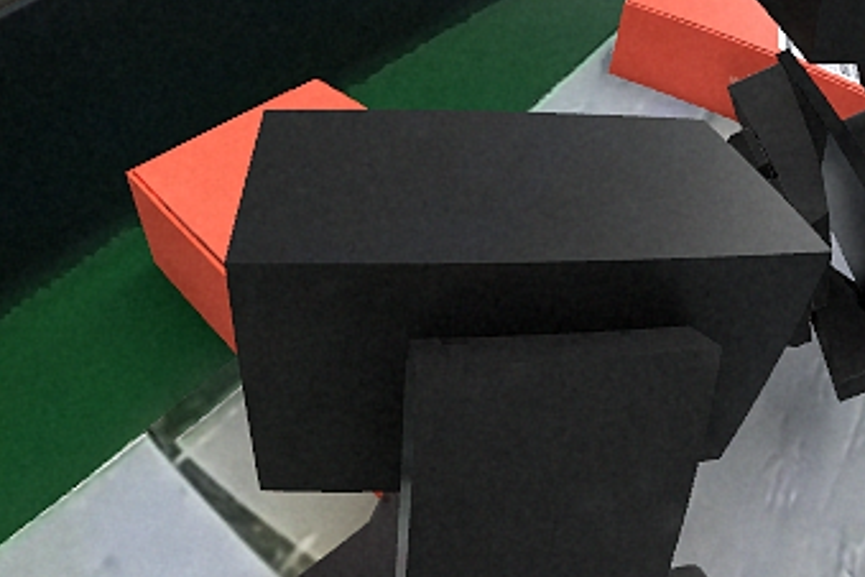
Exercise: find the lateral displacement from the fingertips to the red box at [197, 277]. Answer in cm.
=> Left by 6.2 centimetres.
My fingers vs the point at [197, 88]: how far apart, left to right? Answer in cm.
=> Left by 10.0 centimetres.
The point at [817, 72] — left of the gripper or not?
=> No.
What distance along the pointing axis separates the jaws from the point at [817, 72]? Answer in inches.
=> 5.4 inches.
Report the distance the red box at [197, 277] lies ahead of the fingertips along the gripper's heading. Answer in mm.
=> 57 millimetres.
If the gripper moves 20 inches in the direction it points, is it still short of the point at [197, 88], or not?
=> No.
